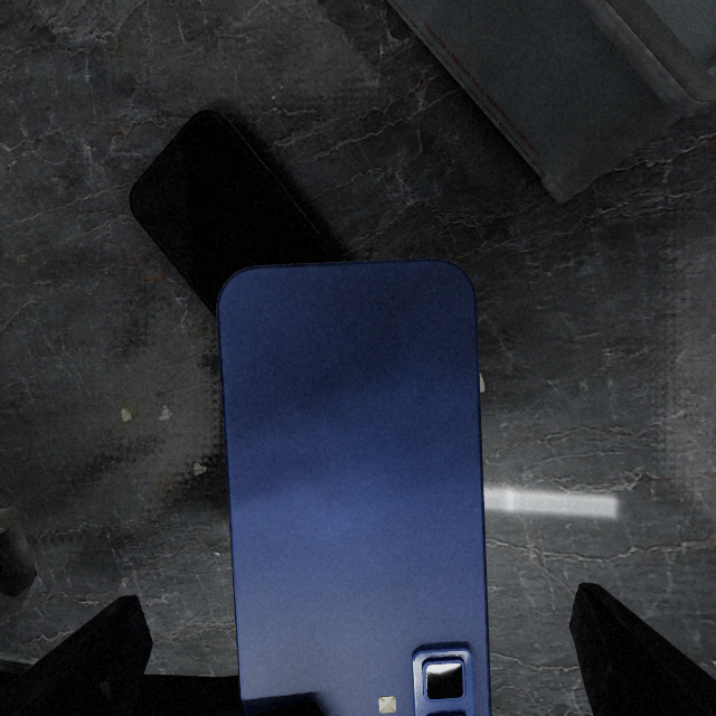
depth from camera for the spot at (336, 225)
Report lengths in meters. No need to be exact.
0.22 m
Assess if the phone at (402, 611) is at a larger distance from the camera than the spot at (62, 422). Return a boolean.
False
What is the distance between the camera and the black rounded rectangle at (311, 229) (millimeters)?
213 mm
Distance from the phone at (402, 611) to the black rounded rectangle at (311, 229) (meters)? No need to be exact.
0.17 m
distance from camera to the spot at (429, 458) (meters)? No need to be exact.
0.12 m
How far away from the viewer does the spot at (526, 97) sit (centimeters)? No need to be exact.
15 cm
